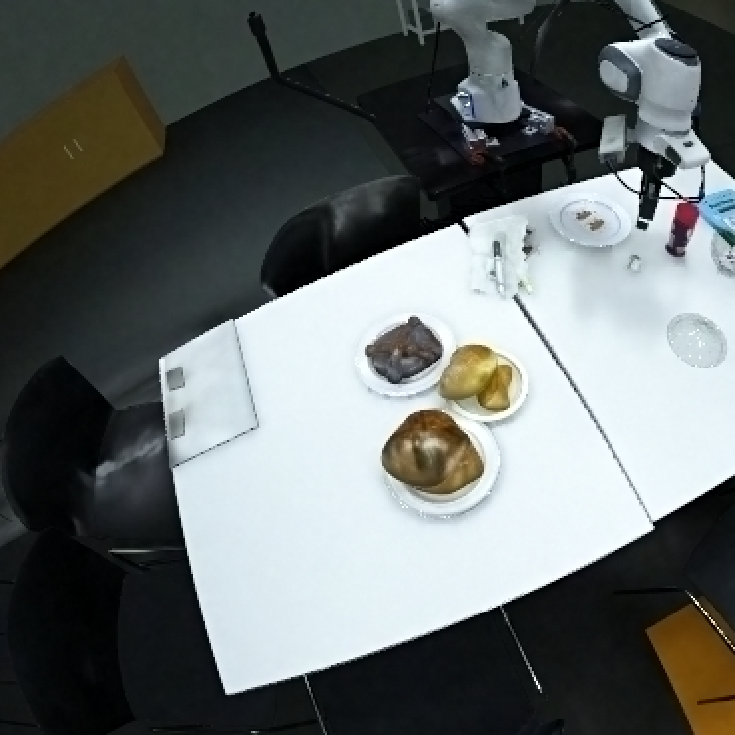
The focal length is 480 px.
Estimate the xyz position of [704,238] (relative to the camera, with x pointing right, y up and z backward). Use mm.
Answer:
(741, 314, -856)

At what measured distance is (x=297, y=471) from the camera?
80.6cm

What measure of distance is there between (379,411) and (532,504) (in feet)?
1.008

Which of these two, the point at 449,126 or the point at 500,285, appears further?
the point at 449,126

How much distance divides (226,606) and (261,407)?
14.77 inches

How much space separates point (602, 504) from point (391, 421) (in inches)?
14.82

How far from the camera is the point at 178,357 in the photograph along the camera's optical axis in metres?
1.027

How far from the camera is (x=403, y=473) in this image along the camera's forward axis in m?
0.678

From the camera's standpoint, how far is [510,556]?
2.094 feet

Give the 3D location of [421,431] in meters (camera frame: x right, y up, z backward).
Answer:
(0.078, -0.092, -0.681)

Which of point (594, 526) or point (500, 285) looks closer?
point (594, 526)

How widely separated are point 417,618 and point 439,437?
0.272 metres

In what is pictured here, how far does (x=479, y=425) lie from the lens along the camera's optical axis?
0.755 meters

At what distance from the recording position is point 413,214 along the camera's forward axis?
3.994 feet

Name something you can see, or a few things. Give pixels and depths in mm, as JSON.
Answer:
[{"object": "large brown bread", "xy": [421, 433], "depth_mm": 678}, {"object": "white plate", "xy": [590, 200], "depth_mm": 977}, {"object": "crumpled white sheet", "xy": [487, 236], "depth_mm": 973}, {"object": "dark brown bread", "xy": [423, 345], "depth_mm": 841}]

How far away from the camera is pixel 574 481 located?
26.44 inches

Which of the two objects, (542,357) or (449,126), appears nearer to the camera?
(542,357)

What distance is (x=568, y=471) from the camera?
0.683 meters
